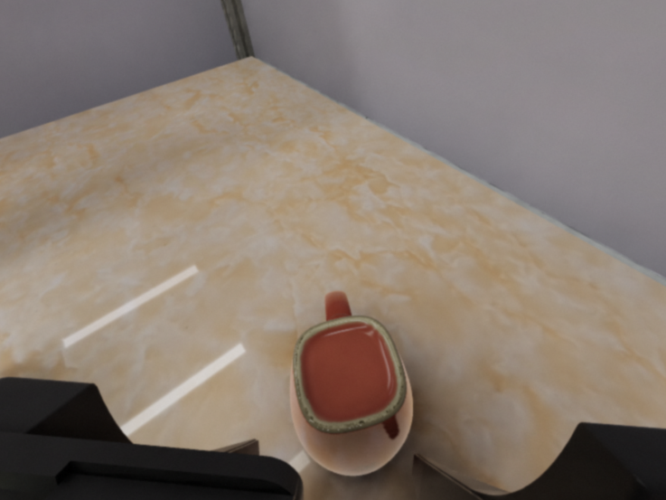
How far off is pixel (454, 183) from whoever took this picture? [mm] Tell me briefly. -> Roughly 312 millimetres from the viewpoint.
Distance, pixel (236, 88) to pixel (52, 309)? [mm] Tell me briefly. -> Around 420 millimetres.
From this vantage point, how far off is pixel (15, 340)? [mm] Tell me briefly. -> The depth is 233 millimetres.
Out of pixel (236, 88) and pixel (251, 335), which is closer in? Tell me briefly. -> Pixel (251, 335) is nearer.
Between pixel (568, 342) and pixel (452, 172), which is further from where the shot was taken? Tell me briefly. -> That would be pixel (452, 172).
